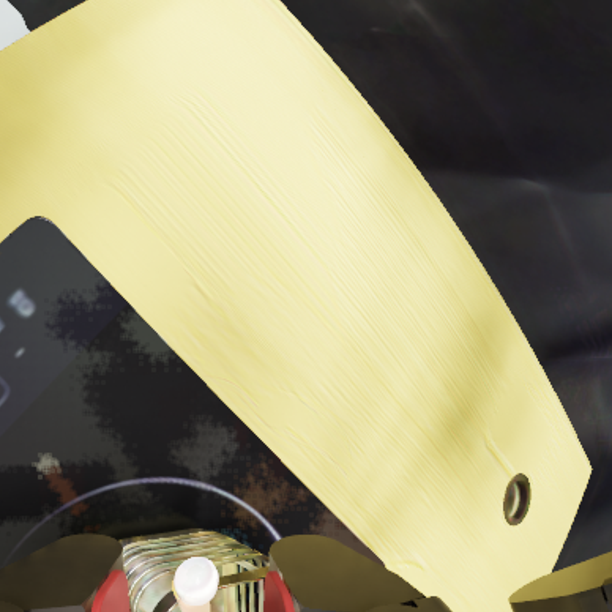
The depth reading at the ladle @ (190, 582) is 5.3 inches.
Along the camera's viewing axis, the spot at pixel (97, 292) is 10.9 inches out.
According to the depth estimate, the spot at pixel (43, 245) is 10.4 inches from the camera.
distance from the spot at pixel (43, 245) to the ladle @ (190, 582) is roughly 7.9 inches
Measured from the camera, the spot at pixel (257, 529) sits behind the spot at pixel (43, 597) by 7.5 inches.
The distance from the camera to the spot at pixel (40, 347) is 10.0 inches.
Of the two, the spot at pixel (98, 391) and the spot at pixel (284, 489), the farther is the spot at pixel (284, 489).
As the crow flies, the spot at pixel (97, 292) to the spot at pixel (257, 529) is 6.7 inches.
